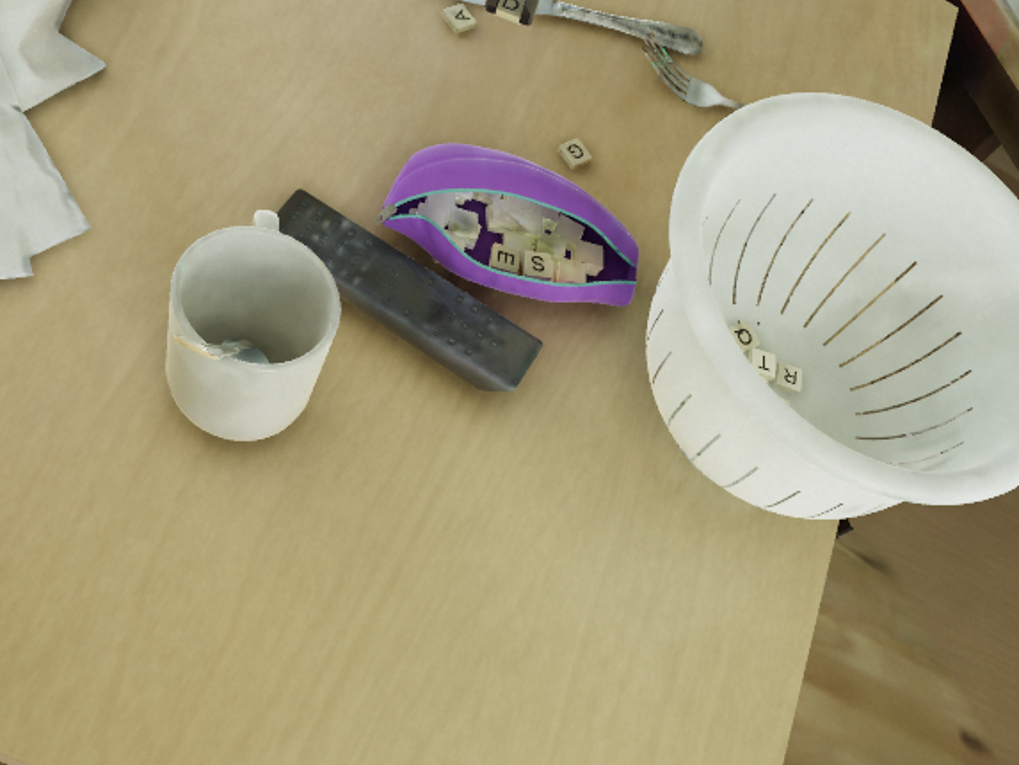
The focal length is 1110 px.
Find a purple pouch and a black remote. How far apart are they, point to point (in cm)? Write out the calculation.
Purple pouch: pixel (472, 207), depth ≈ 74.4 cm
Black remote: pixel (365, 281), depth ≈ 67.2 cm
Gap in the image plane ≈ 9.1 cm
Depth gap = 74.4 − 67.2 = 7.2 cm
Total distance = √(gap in the image plane² + depth gap²) = √(9.1² + 7.2²) = 11.6 cm
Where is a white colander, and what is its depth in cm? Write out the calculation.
Location: (998, 278)
Opposite edges: (864, 99), (864, 514)
Size in pixels = 514 − 99 = 415 px
Physical size ≈ 24.8 cm
Depth = focal length × physical size / size in pixels = 1110 × 24.8 / 415 = 66.3 cm
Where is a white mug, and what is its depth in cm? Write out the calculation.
Location: (280, 271)
Opposite edges: (203, 430), (282, 233)
Size in pixels = √((282 − 203)² + (430 − 233)²) = 212 px
Physical size ≈ 11.4 cm
Depth = focal length × physical size / size in pixels = 1110 × 11.4 / 212 = 59.7 cm
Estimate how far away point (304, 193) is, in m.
0.684
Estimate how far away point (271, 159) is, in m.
0.707
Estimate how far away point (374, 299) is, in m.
0.669
